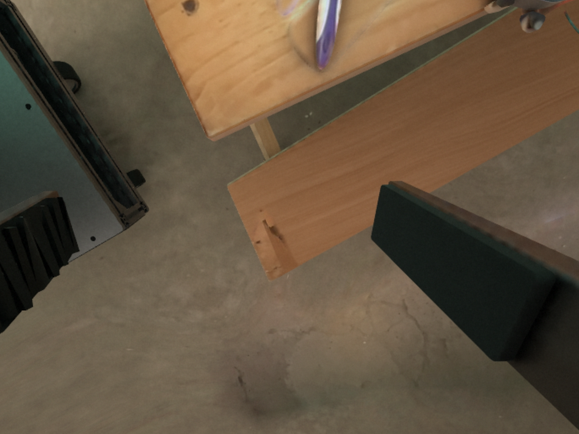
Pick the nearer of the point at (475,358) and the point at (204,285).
The point at (204,285)
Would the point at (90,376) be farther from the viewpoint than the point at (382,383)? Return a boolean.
False
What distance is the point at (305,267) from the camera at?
Around 103.8cm
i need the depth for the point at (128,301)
Around 91.6cm
